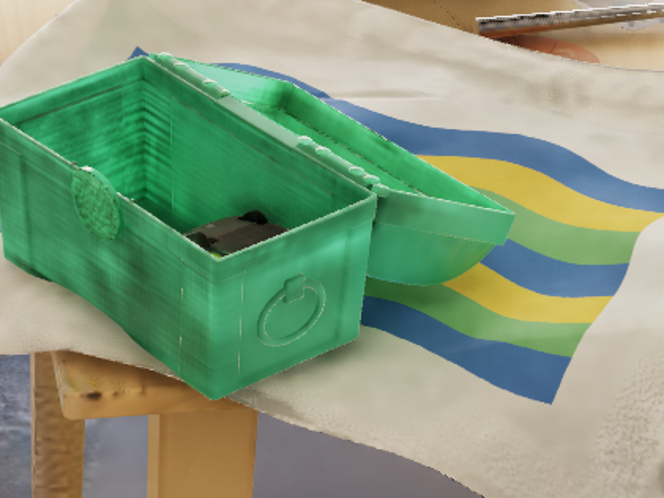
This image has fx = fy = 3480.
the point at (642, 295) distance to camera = 4.3ft.
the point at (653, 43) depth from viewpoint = 4.9ft.
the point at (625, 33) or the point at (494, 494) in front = The point at (494, 494).
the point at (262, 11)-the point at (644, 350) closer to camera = The point at (644, 350).
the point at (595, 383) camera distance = 4.2ft.
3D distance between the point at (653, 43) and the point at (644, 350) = 0.9ft.
